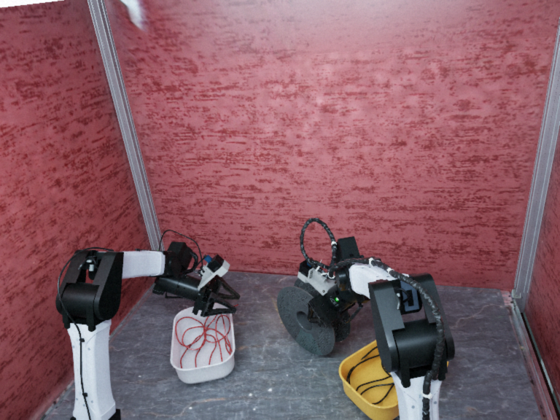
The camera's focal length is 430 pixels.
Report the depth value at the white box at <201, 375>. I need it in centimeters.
about 106.6 centimeters
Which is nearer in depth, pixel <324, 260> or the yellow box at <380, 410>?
the yellow box at <380, 410>
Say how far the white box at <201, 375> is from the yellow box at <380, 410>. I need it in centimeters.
about 43.4 centimeters
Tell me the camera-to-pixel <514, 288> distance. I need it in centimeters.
about 130.5 centimeters
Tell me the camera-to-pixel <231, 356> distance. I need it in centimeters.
about 107.0 centimeters
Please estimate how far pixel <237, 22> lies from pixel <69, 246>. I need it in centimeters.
about 75.2 centimeters
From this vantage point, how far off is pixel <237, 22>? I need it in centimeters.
about 115.1 centimeters
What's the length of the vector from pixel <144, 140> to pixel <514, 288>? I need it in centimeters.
about 124.0 centimeters
